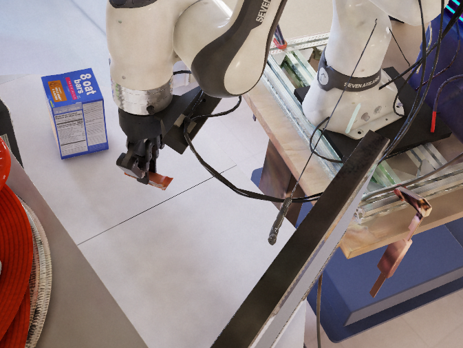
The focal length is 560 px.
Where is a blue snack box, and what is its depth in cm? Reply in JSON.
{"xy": [69, 115], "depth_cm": 101.2}
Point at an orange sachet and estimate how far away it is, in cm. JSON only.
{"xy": [155, 178], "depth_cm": 95.7}
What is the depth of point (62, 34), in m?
2.450
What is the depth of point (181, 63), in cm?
224.8
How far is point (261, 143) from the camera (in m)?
2.188
